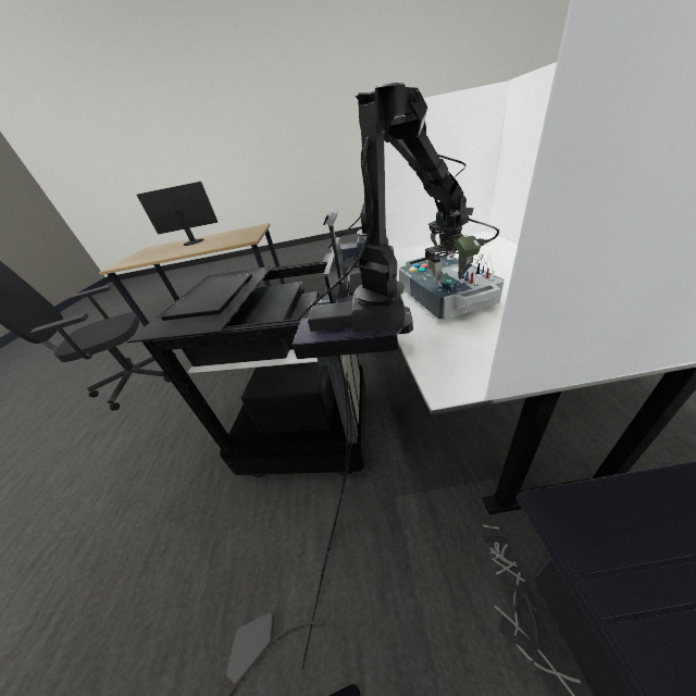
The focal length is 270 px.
Given the point at (446, 281) and the point at (340, 442), return the one farther from the camera. Tell me briefly. The point at (340, 442) is the more distant one.
Let me know the depth of the point at (240, 314). Tell me briefly. The point at (240, 314) sits about 103.4 cm away.
Which is farther out, the point at (459, 376) or the point at (247, 458)? Tell me briefly. The point at (247, 458), it's more distant.
how far is it the point at (459, 376) to the point at (234, 302)
Tell me briefly. Estimated: 77.8 cm.
What's the distance from my viewpoint to the point at (234, 302)? Tell me briefly. Somewhere near 96.7 cm.
